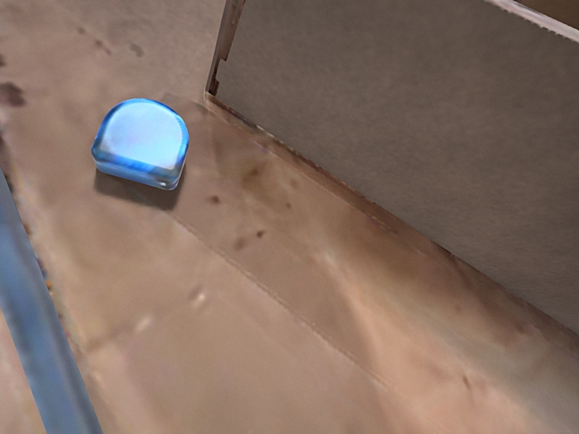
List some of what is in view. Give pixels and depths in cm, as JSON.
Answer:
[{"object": "blue tape measure", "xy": [151, 159], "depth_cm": 24.9}]

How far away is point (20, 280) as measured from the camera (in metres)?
0.222

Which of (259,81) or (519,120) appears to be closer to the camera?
(519,120)

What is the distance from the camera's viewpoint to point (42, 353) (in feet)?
0.709

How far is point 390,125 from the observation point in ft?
0.865

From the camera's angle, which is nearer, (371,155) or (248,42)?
(248,42)

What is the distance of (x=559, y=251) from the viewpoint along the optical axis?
0.311 meters

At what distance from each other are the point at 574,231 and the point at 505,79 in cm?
17.5

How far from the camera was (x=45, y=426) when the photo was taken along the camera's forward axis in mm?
207

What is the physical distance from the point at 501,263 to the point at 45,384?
439 millimetres

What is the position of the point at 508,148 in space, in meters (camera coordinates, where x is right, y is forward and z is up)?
(0.164, 0.239, 0.051)

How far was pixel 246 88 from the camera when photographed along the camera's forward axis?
0.970 feet

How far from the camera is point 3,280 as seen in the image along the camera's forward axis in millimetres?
219

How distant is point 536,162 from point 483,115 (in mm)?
59

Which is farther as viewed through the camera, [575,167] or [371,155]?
[371,155]

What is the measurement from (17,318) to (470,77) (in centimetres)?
34.1

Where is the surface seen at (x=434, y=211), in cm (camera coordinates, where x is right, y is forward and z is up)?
(15.2, 33.6, 0.6)

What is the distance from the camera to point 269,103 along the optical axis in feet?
0.985
